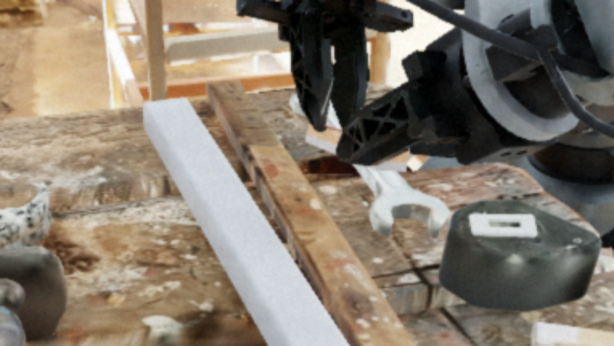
The small wooden offcut at (x=577, y=343) or the wooden frames at (x=257, y=37), farther from camera?
The wooden frames

how far away is the steel double ended wrench at (x=386, y=190) from the wooden frames at (x=257, y=37)
95.8 cm

Point (x=320, y=84) is how far from the white profile at (x=304, y=327)?
14.0 cm

Looking at this photo, what's the depth of the white profile at (x=304, y=327)?
48.3 cm

Is the steel double ended wrench at (x=386, y=190) farther from the camera than the black tape measure at (x=484, y=238), or is it the other way around?
The steel double ended wrench

Is point (x=521, y=266) nearer than 29 cm to the camera or not?
No

Depth-wise, how much farther is point (x=603, y=203) than point (x=283, y=288)?
22.5 cm

